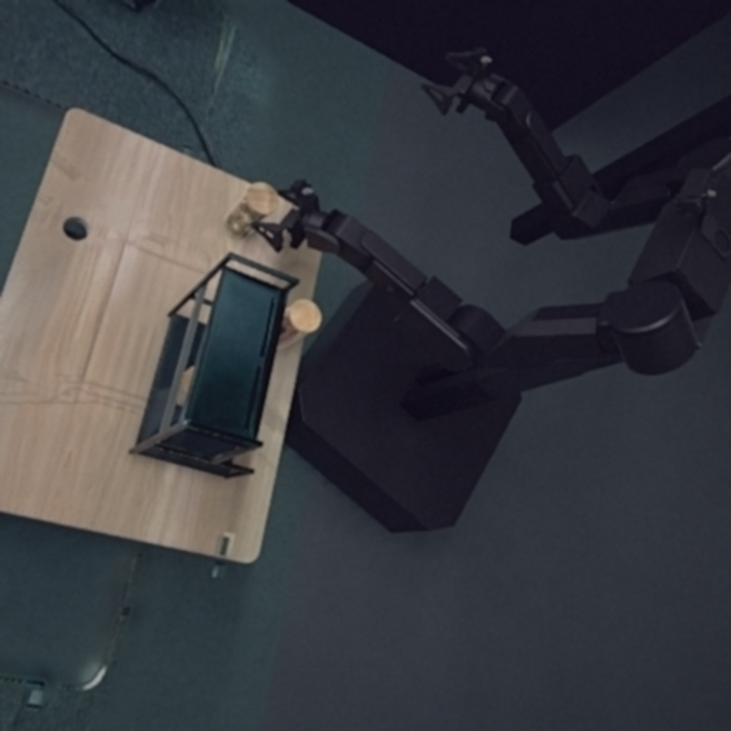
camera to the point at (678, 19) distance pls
2.41 m.

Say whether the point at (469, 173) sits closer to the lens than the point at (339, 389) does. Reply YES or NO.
NO.

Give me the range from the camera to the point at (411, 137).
2.76 m.

